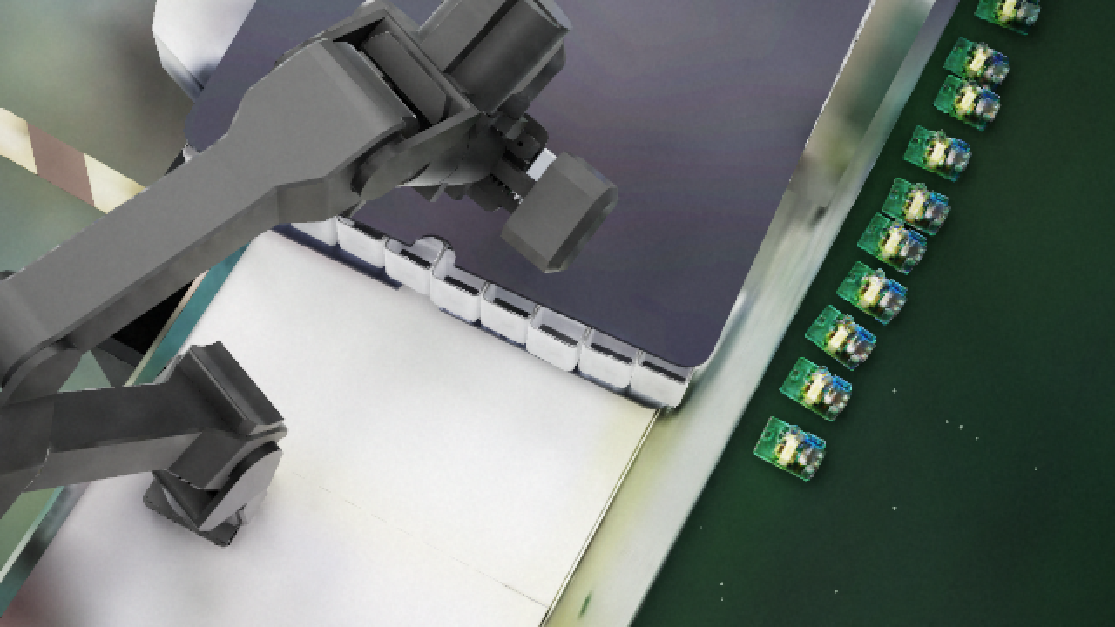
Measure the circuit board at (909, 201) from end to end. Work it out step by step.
Physical size ≈ 4.3 cm
Opposite edges: (890, 192), (945, 218)
Size in pixels = sqrt((945 - 890)^2 + (218 - 192)^2) = 61 px
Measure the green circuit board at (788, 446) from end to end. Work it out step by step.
Physical size ≈ 4.4 cm
Opposite edges: (762, 433), (820, 463)
Size in pixels = sqrt((820 - 762)^2 + (463 - 433)^2) = 65 px
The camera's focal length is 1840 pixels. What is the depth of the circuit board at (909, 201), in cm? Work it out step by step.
Distance = focal length * physical size / size in pixels = 1840 * 4.3 / 61 = 129.7 cm
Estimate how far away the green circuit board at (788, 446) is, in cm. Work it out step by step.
Distance = focal length * physical size / size in pixels = 1840 * 4.4 / 65 = 124.6 cm
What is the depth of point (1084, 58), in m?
1.39
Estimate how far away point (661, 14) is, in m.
1.30
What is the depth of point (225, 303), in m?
1.26
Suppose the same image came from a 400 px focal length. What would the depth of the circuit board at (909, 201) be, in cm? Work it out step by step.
Distance = focal length * physical size / size in pixels = 400 * 4.3 / 61 = 28.2 cm
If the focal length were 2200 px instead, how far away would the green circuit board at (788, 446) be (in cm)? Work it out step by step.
Distance = focal length * physical size / size in pixels = 2200 * 4.4 / 65 = 148.9 cm
